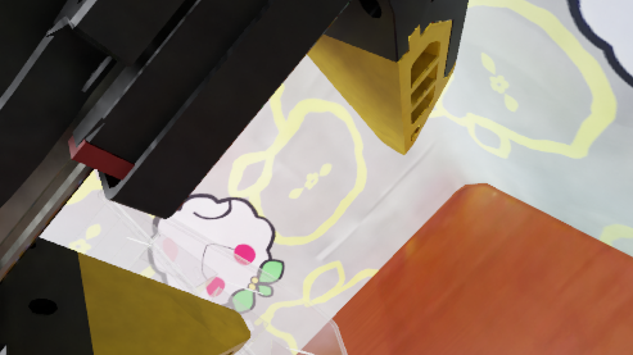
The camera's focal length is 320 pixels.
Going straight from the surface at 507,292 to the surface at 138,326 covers 31 cm.
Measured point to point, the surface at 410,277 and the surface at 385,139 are 32 cm apart.
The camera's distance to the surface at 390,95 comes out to 9 cm.
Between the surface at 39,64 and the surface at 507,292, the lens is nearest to the surface at 39,64.
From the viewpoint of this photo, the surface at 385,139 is 13 cm away.
